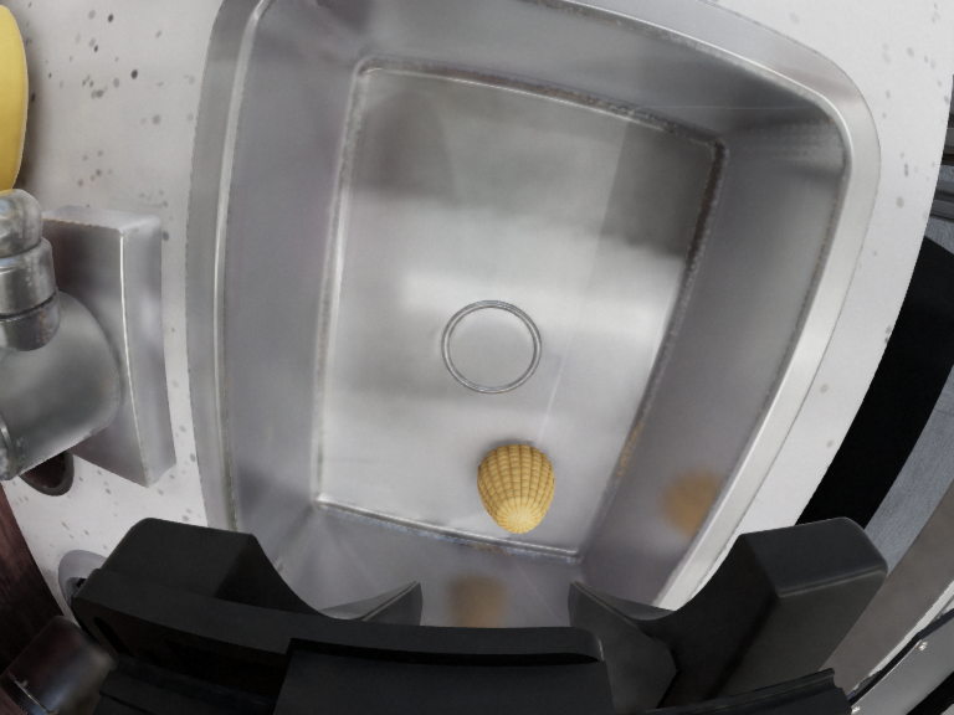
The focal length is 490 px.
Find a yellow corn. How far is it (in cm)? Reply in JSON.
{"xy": [514, 503], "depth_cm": 18.2}
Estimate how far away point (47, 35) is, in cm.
9.1
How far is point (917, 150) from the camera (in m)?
0.09
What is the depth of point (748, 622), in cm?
4.5
